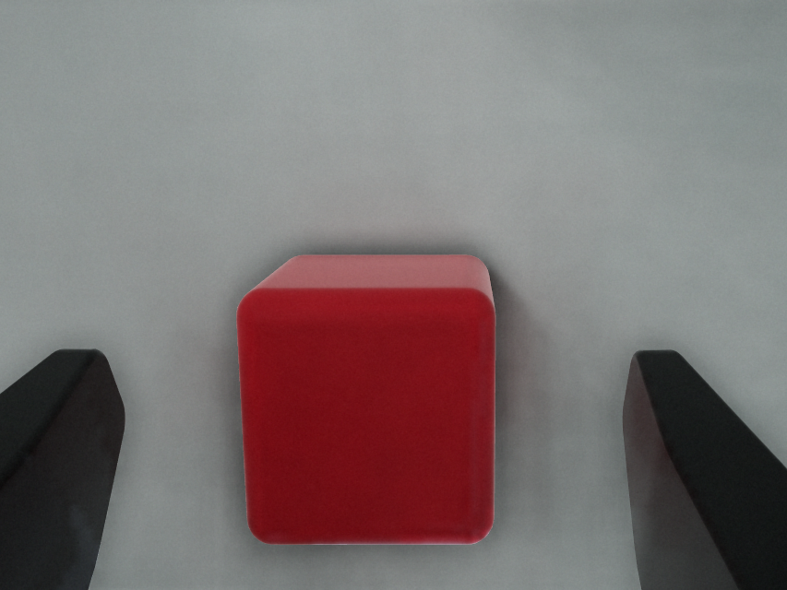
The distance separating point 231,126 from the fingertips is 3.8 cm.
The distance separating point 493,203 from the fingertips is 3.0 cm.
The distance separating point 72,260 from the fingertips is 4.6 cm.
